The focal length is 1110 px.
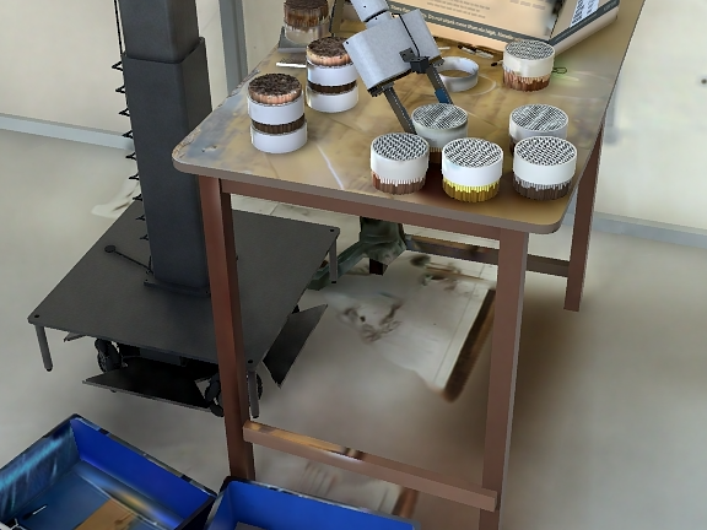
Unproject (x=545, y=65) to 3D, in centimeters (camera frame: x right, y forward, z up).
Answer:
(35.8, 207.1, 37.2)

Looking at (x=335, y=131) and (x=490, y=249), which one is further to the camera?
(x=490, y=249)

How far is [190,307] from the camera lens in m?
2.55

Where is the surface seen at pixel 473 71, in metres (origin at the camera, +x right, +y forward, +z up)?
(0.232, 2.156, 0.375)

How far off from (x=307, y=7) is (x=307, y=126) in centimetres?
35.2

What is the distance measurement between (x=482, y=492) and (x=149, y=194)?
0.98m

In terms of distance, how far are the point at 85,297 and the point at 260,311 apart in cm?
42.1

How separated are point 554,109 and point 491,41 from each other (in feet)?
1.20

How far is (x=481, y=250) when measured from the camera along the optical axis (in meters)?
3.01

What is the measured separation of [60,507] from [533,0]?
1463mm

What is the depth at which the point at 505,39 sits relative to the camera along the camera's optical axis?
2192 mm

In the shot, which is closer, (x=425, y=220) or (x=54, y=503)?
(x=425, y=220)

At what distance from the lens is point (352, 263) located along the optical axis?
299.9 cm

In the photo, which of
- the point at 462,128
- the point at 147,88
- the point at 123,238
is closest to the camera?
the point at 462,128

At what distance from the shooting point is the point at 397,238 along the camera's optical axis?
3.01 m

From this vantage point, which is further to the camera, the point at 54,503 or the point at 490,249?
the point at 490,249

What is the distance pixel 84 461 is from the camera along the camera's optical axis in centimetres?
253.9

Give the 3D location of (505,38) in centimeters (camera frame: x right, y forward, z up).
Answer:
(29.9, 219.0, 44.7)

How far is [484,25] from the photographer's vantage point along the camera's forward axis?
220.4cm

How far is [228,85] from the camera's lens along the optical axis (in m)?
3.47

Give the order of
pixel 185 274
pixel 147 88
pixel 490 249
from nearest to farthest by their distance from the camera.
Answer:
pixel 147 88 → pixel 185 274 → pixel 490 249

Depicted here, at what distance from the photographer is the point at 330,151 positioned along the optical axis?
192.5 centimetres

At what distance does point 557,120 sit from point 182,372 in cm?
115.7
